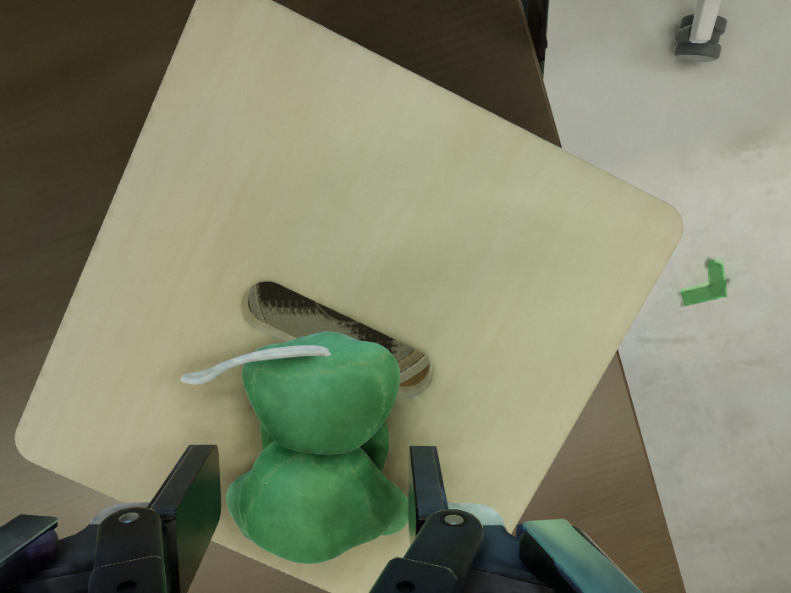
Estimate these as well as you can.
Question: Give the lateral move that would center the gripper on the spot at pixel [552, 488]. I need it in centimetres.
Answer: 10.1 centimetres right

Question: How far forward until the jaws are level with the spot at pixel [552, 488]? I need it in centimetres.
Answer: 12.7 centimetres

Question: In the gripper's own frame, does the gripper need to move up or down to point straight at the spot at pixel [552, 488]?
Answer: down

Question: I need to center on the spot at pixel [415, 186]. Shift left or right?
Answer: right

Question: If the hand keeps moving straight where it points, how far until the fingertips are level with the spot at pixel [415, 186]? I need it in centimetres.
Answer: 1.2 centimetres

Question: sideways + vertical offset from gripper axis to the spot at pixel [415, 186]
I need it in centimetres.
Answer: 2.8 centimetres right; 8.0 centimetres up

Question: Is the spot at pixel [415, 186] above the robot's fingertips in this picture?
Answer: yes

